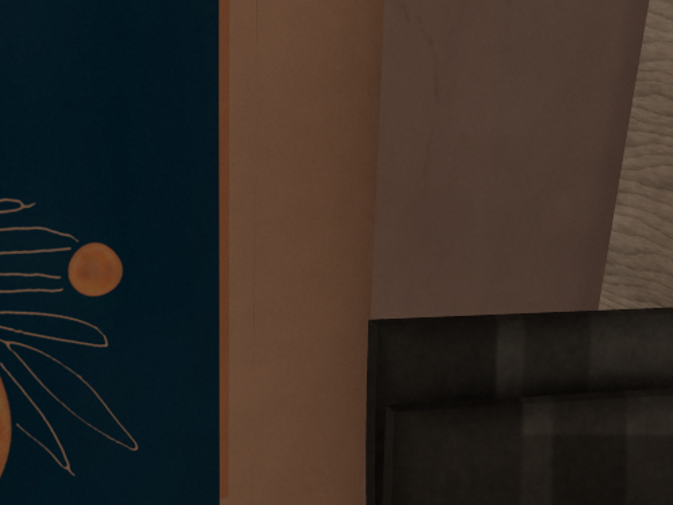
Operator: Roughly how much farther back than the surface at (670, 220) is the surface at (113, 220), in inches? Number only.
Robot: 8.2
Operator: Roughly how much farther back than the surface at (421, 474) is the surface at (348, 49), in inches? Number only.
Robot: 19.4
Operator: Range to the surface at (177, 29), in inches? Number only.
Robot: 23.1
Operator: Estimate the true distance between the surface at (177, 29) and the surface at (421, 474). Answer in inches. Number only.
Robot: 18.4
Operator: Tell me the distance between the camera and the surface at (617, 142). Answer in inches. Number only.
Robot: 20.3
Operator: how far away is the surface at (118, 438) from the camera in this shot
Answer in inches. Number only.
Robot: 24.2
